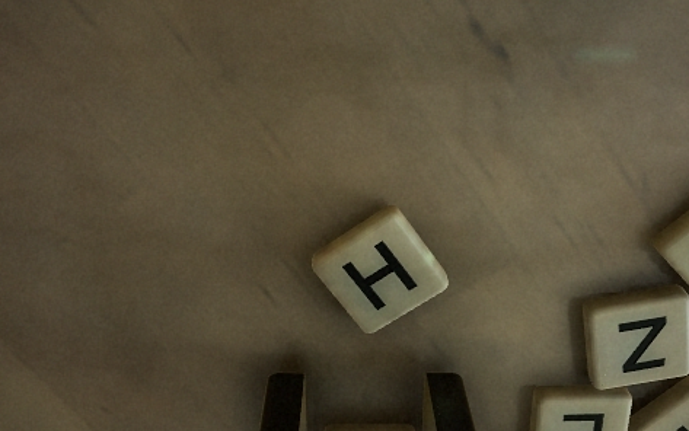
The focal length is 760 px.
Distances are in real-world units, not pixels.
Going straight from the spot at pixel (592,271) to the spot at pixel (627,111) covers 3.1 centimetres.
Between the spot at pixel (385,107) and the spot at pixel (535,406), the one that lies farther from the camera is the spot at pixel (535,406).
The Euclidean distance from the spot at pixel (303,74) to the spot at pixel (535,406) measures 8.0 centimetres.
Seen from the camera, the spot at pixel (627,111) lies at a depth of 13.1 centimetres.
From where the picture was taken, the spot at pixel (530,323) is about 14.8 centimetres away.
